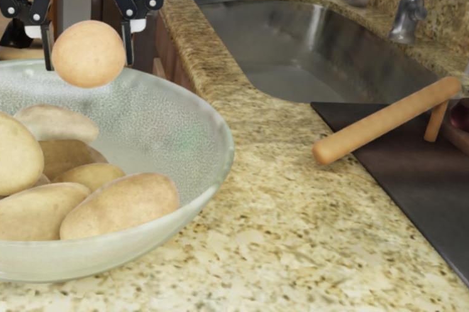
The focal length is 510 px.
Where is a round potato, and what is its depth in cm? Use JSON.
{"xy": [96, 59], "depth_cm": 37.8}
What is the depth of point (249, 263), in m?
0.432
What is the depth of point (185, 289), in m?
0.400
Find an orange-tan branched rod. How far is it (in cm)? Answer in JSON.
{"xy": [375, 122], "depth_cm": 59.0}
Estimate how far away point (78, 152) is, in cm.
46.8
